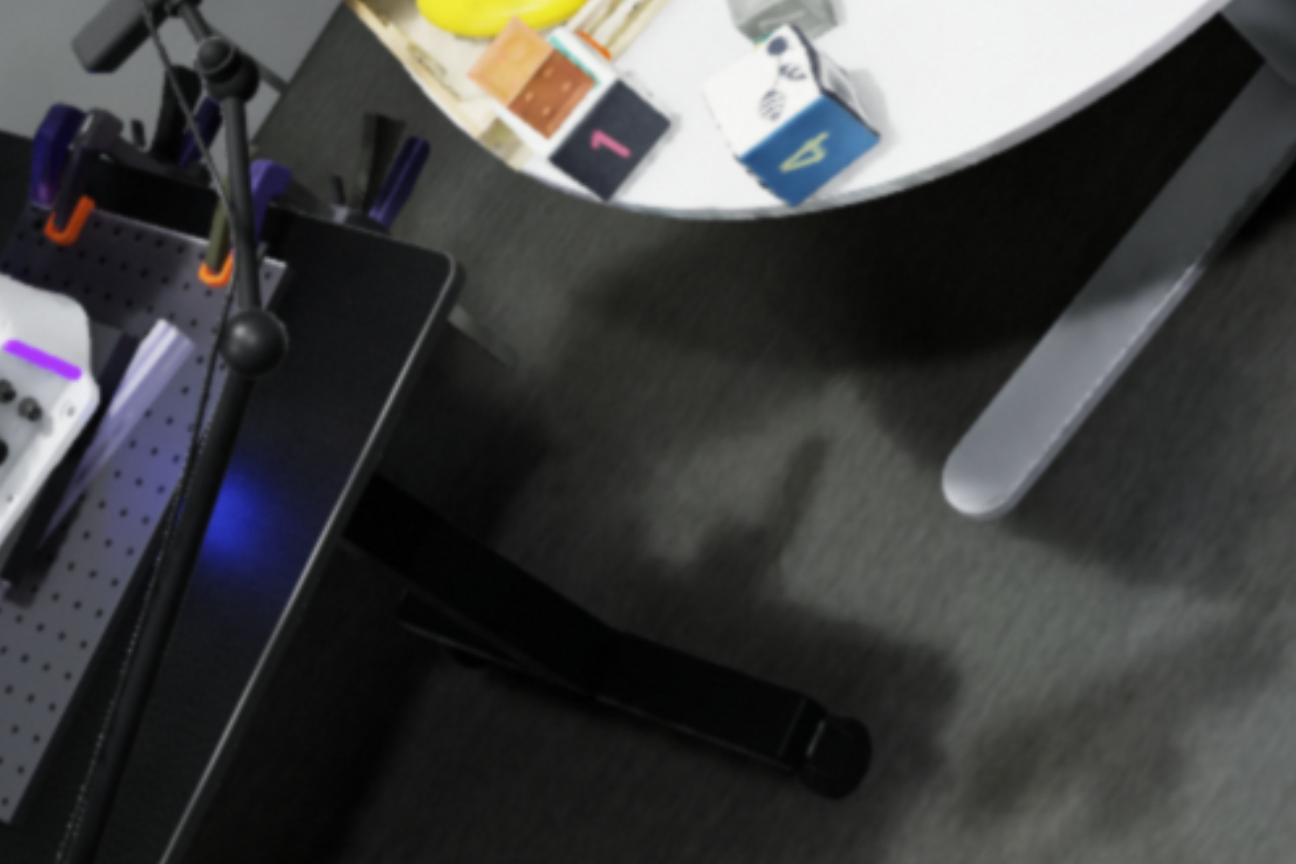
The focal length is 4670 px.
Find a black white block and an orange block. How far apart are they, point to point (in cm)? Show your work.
Black white block: at (600, 126), depth ≈ 326.7 cm
Orange block: at (553, 85), depth ≈ 324.3 cm
Gap in the image plane ≈ 4.4 cm
Depth gap = 326.7 - 324.3 = 2.4 cm
Total distance = √(gap in the image plane² + depth gap²) = √(4.4² + 2.4²) = 5.0 cm
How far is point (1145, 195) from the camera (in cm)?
398.3
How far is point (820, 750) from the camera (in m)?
3.832
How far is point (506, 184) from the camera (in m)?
4.448
